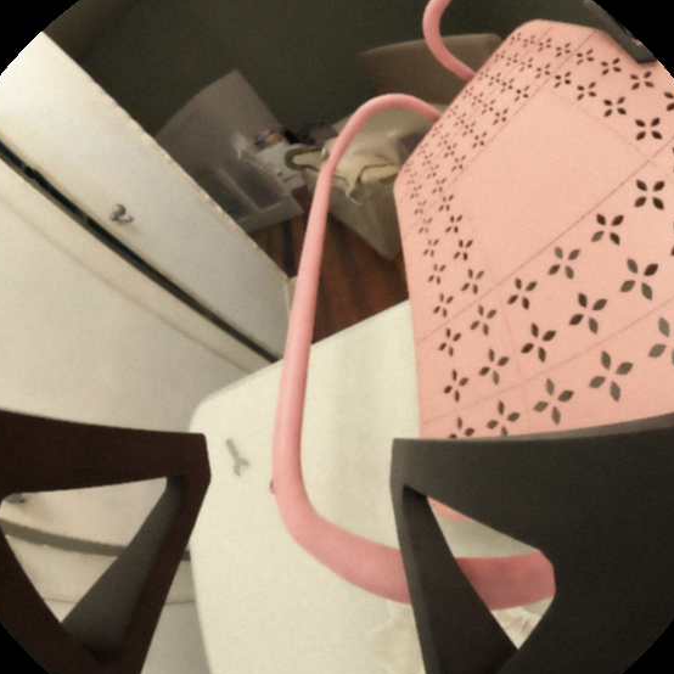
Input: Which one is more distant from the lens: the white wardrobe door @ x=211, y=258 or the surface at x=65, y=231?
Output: white wardrobe door @ x=211, y=258
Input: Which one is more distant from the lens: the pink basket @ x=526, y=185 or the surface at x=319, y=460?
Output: surface at x=319, y=460
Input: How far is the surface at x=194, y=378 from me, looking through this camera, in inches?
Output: 23
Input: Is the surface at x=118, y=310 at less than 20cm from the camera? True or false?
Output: false
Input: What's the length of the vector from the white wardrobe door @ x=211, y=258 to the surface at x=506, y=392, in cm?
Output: 86
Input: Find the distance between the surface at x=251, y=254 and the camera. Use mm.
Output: 1108
